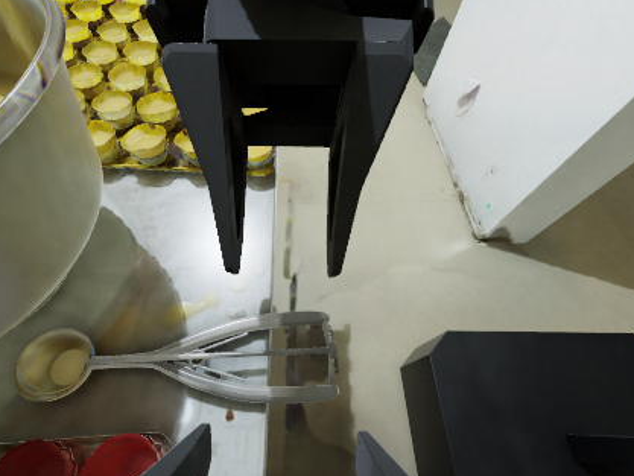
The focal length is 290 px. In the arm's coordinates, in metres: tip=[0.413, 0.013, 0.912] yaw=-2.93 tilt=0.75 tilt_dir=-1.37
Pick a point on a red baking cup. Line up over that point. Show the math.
Red baking cup: at (29, 464)
Spot straight below the gripper: (284, 424)
Offset right in the picture: about -0.144 m
Offset up in the picture: about -0.021 m
Picture right, in the arm's axes = (cos(yaw), sin(yaw)) = (cos(-2.93), sin(-2.93)) = (-0.978, -0.210)
Picture up, in the arm's axes = (-sin(yaw), cos(yaw)) = (0.210, -0.978)
Move = offset right * picture right + offset up * picture up = -0.144 * (-0.978, -0.210) + (-0.021) * (0.210, -0.978) = (0.136, 0.051) m
Target = tip + move = (0.413, 0.013) + (0.136, 0.051) = (0.549, 0.064) m
Distance to move = sqrt(0.136^2 + 0.051^2) = 0.145 m
Already lined up (within 0.02 m)? 0.145 >= 0.02, so no
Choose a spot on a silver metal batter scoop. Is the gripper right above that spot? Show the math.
Silver metal batter scoop: at (61, 352)
Spot straight below the gripper: (284, 424)
Offset right in the picture: about -0.158 m
Offset up in the picture: about 0.042 m
Picture right, in the arm's axes = (cos(yaw), sin(yaw)) = (cos(-2.93), sin(-2.93)) = (-0.978, -0.210)
Picture up, in the arm's axes = (-sin(yaw), cos(yaw)) = (0.210, -0.978)
Move = offset right * picture right + offset up * picture up = -0.158 * (-0.978, -0.210) + 0.042 * (0.210, -0.978) = (0.163, -0.008) m
Target = tip + move = (0.413, 0.013) + (0.163, -0.008) = (0.576, 0.005) m
Distance to move = sqrt(0.163^2 + (-0.008)^2) = 0.163 m
Lined up (within 0.02 m)? 0.163 >= 0.02, so no
